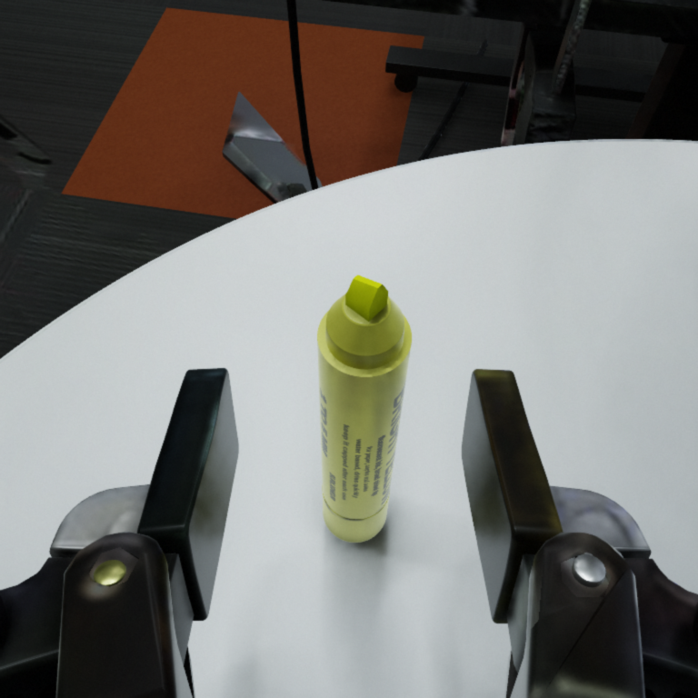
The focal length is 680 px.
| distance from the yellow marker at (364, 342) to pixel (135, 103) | 1.469 meters |
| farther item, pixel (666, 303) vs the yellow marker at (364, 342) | pixel (666, 303) |
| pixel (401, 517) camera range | 0.192 meters |
